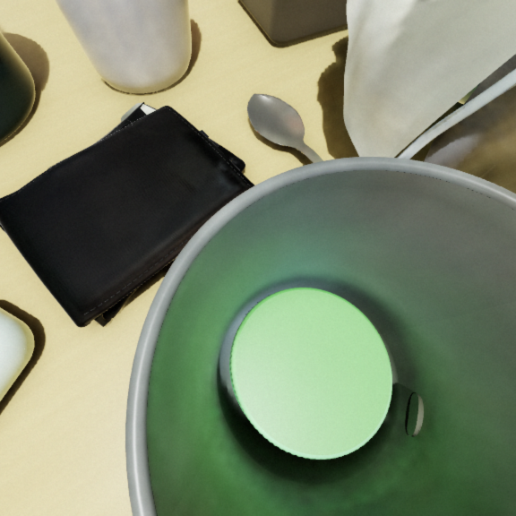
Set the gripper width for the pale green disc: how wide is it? 57 mm
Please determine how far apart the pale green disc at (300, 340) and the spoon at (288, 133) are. 128 mm
